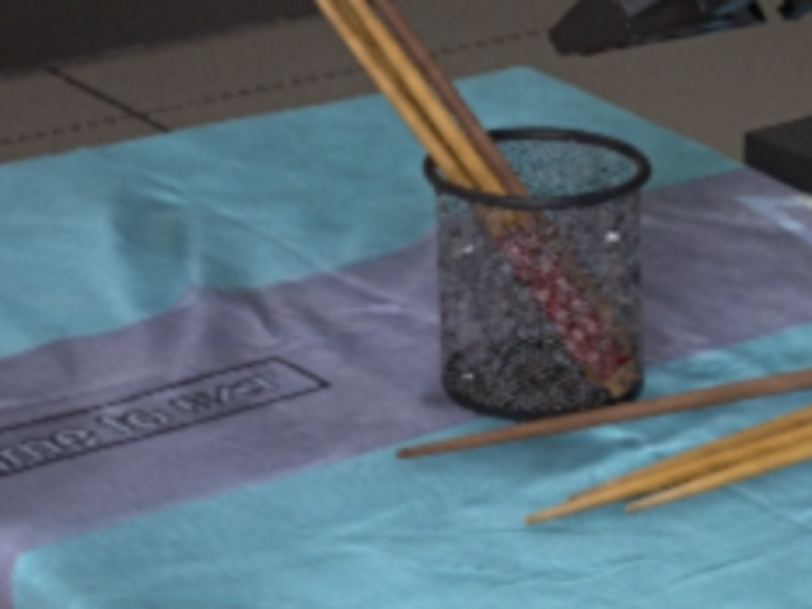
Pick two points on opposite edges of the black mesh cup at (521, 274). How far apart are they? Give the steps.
Actual size ≈ 8.2 cm
Edge pixels: (438, 274), (640, 274)
Apparent size = 640 - 438 = 202 px
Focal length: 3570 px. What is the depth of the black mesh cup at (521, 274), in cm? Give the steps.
Distance = focal length * actual size / apparent size = 3570 * 8.2 / 202 = 144.9 cm
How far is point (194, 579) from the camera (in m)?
1.32
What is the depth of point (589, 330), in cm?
145.1
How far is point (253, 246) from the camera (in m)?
1.64
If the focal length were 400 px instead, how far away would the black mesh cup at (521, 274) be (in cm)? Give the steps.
Distance = focal length * actual size / apparent size = 400 * 8.2 / 202 = 16.2 cm
